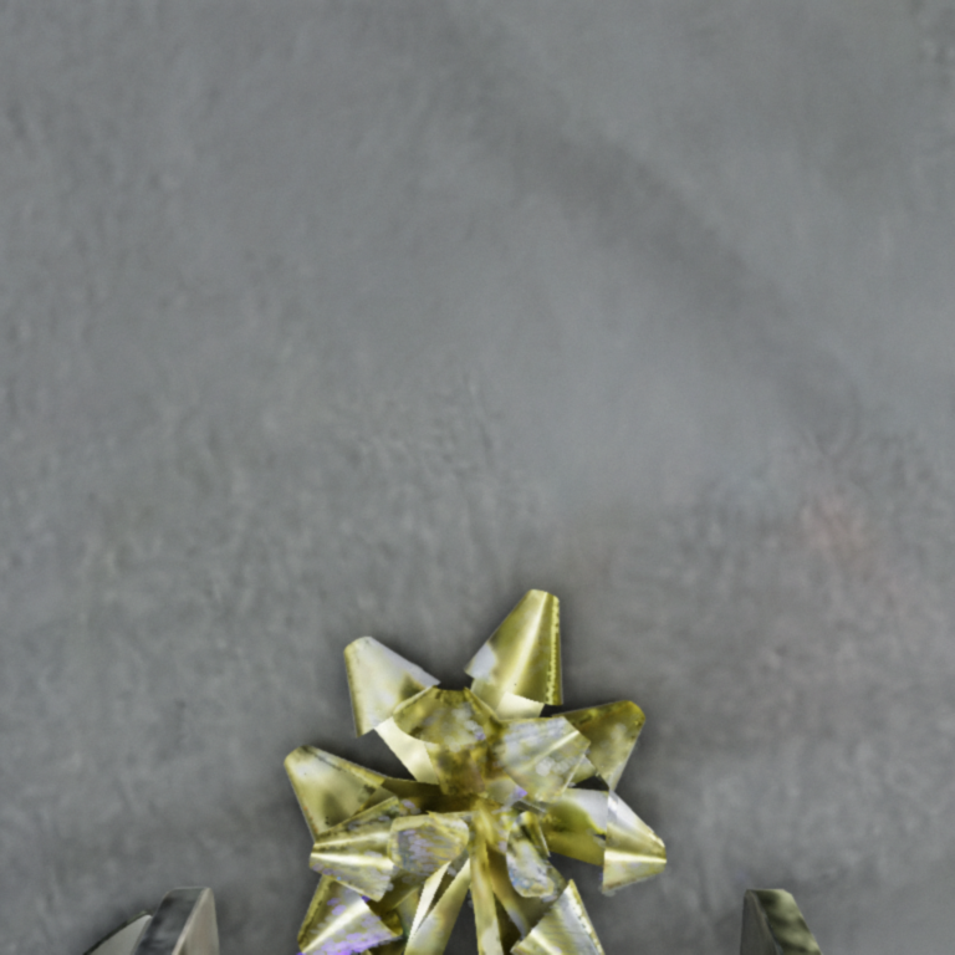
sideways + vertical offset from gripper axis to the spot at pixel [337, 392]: Left: 2.7 cm, up: 8.6 cm
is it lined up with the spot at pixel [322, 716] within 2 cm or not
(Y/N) N
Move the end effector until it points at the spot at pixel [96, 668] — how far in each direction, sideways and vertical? Left: 7.6 cm, up: 3.1 cm
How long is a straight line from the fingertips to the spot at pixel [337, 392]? 9.3 cm
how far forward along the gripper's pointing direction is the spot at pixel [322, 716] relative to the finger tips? 1.8 cm
